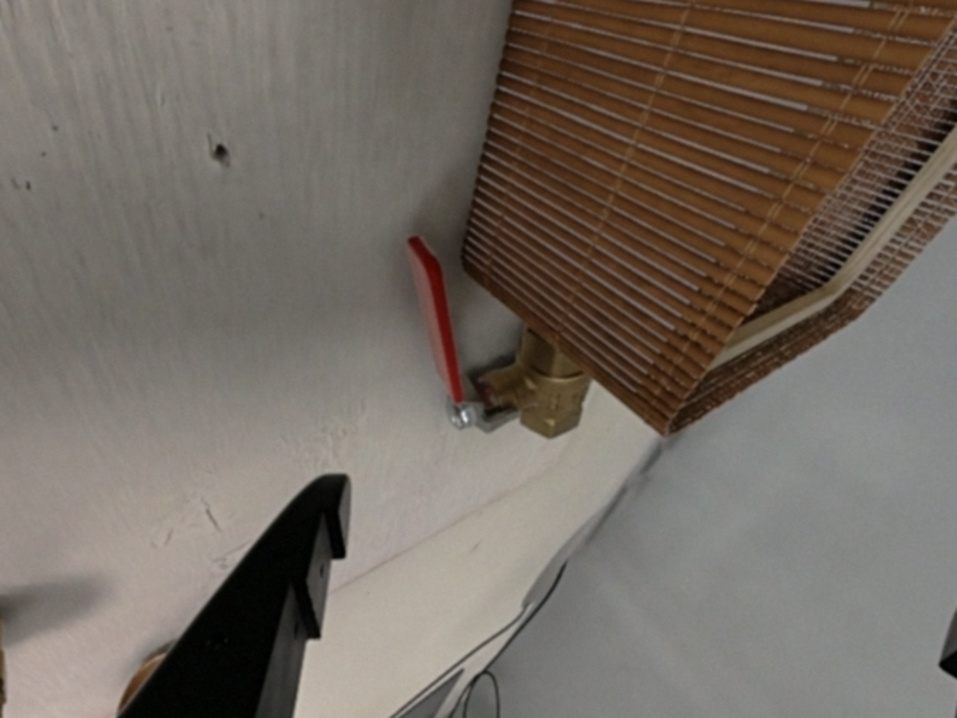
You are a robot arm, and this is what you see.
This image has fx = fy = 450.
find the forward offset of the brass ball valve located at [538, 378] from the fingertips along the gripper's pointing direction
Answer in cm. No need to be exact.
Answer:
8
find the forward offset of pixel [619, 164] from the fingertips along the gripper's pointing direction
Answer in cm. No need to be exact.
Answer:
4
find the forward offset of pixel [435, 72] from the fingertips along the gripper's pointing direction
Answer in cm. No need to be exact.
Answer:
6
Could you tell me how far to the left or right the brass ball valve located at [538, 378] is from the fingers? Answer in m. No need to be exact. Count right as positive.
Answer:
+0.04
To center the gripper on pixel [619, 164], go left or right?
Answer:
right
